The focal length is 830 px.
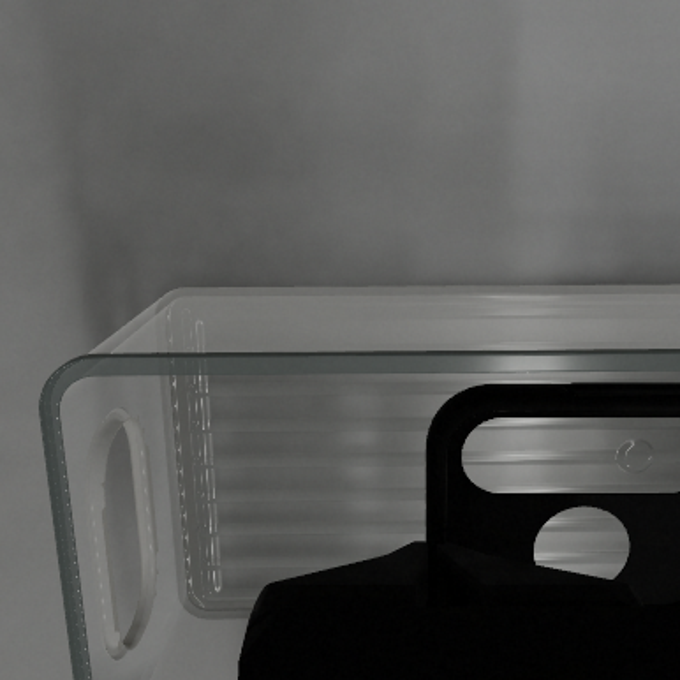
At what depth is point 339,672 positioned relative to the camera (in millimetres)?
87

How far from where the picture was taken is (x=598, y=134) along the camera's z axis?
0.648 ft

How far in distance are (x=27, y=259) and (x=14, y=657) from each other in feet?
0.381

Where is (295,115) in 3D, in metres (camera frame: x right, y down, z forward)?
(-0.010, -0.054, 0.200)

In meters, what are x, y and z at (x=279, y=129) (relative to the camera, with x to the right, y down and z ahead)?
(-0.014, -0.051, 0.201)

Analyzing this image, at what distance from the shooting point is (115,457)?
22.5cm

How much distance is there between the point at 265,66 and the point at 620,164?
89mm

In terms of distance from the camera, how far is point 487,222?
0.204 m

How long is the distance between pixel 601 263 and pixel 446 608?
0.134 m

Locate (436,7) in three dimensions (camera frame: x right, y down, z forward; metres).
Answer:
(0.023, -0.077, 0.192)

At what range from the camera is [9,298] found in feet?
0.706

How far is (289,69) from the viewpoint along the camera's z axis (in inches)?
7.77

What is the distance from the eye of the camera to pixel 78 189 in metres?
0.207

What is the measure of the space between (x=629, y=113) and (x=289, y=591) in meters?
0.150

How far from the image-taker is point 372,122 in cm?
19.9

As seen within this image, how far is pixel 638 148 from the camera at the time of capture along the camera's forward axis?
0.198 m
